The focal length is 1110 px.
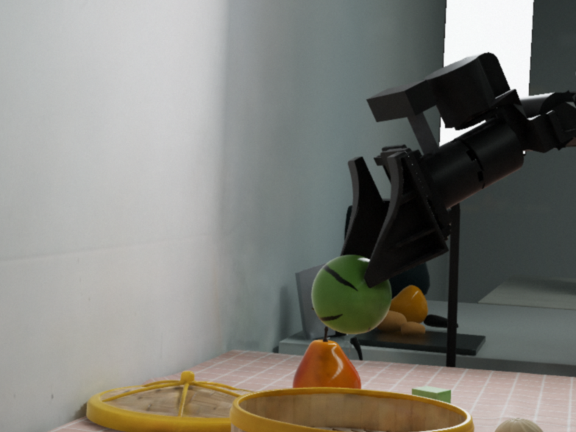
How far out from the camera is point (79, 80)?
1198mm

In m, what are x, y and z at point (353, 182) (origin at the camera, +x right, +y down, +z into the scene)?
(0.065, -0.033, 1.107)

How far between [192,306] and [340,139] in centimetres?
117.1

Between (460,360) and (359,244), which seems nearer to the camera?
(359,244)

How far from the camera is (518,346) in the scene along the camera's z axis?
2.228 meters

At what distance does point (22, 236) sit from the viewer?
108.5 cm

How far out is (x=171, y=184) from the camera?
1508 millimetres

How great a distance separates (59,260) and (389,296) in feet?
1.190

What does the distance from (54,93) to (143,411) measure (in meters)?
0.345

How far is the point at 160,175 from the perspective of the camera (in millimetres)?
1463

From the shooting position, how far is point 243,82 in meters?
1.840

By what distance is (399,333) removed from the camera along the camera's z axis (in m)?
2.270

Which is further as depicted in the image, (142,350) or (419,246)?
(142,350)

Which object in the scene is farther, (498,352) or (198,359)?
(498,352)

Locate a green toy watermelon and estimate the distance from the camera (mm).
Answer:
(364, 306), 1016 mm

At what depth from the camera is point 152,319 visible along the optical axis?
1.464 m

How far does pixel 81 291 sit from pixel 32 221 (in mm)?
152

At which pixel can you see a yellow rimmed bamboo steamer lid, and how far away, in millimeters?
(171, 416), 1155 millimeters

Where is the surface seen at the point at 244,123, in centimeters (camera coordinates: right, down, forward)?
(-7.3, -15.5, 185.7)
